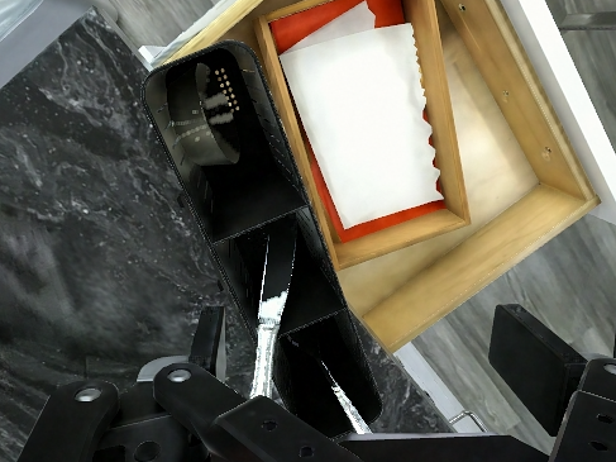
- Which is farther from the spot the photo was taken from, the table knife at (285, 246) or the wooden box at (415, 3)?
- the wooden box
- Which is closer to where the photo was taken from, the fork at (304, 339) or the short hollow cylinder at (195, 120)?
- the short hollow cylinder
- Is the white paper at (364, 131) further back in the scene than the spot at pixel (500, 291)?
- nope
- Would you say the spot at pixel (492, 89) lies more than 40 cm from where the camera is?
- yep
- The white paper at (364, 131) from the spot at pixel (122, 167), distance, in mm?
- 268 mm
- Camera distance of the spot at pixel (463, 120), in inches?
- 21.8 in
